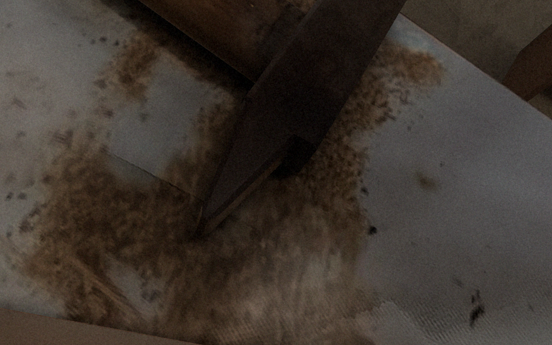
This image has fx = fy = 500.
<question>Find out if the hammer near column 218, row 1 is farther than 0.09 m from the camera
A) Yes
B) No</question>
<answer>A)</answer>
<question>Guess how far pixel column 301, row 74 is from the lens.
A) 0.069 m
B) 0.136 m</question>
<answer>B)</answer>
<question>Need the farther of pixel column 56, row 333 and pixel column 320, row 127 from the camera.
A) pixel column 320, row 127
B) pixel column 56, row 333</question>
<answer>A)</answer>
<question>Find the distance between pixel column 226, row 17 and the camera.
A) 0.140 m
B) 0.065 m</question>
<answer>A)</answer>
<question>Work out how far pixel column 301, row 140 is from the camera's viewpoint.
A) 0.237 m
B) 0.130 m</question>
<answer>B)</answer>
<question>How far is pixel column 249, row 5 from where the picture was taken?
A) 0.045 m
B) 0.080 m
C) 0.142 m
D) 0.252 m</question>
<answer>C)</answer>
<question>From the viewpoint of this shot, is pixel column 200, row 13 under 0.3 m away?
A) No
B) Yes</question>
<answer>B)</answer>
